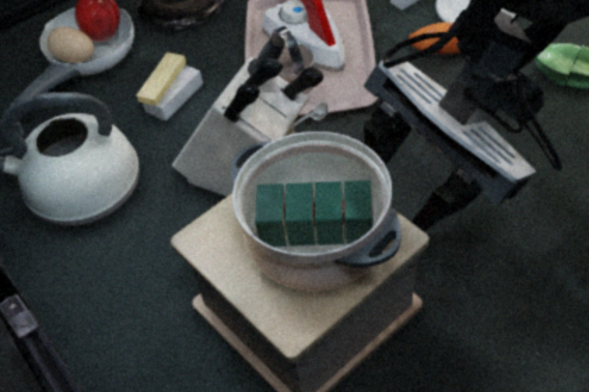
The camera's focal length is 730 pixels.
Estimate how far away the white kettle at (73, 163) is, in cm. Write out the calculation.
Physical size ~ 13.9 cm
Endpoints: (13, 105), (118, 207)
Size in pixels = sqrt((118 - 13)**2 + (207 - 105)**2) = 146 px
Depth = focal length * physical size / size in pixels = 730 * 13.9 / 146 = 69.5 cm
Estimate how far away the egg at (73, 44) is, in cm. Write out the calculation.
Physical size ~ 5.4 cm
Endpoints: (47, 44), (93, 44)
Size in pixels = 93 - 47 = 46 px
Depth = focal length * physical size / size in pixels = 730 * 5.4 / 46 = 85.7 cm
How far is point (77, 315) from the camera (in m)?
0.679
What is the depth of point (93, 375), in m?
0.641
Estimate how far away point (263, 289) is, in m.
0.552
